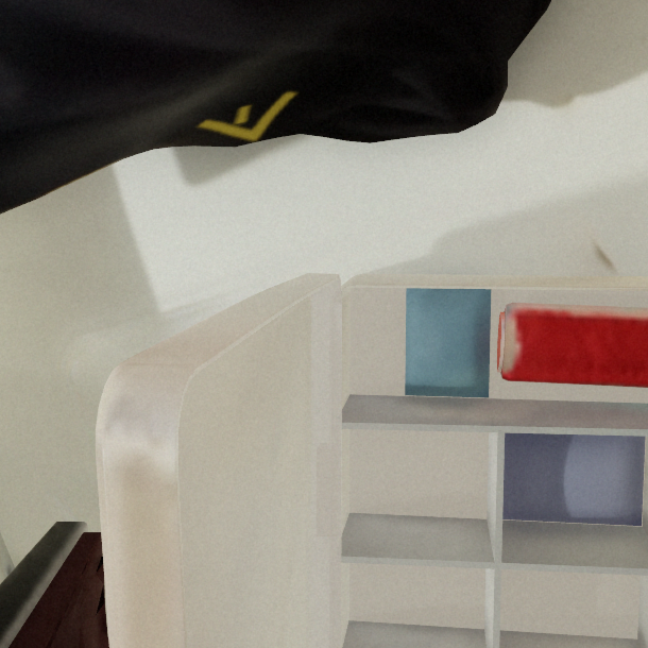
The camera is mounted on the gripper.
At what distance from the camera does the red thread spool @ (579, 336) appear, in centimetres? From the viewpoint of this photo, the red thread spool @ (579, 336) is 21.9 centimetres away.
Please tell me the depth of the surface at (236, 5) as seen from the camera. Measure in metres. Relative to the camera, the surface at (236, 5) sits at a depth of 0.157 metres.
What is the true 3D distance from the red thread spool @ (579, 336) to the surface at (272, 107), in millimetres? The direct distance between the red thread spool @ (579, 336) and the surface at (272, 107) works out to 93 millimetres.
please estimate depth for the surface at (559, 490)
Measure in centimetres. The surface at (559, 490) sits 22.6 centimetres from the camera.
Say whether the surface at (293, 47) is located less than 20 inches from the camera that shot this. Yes.
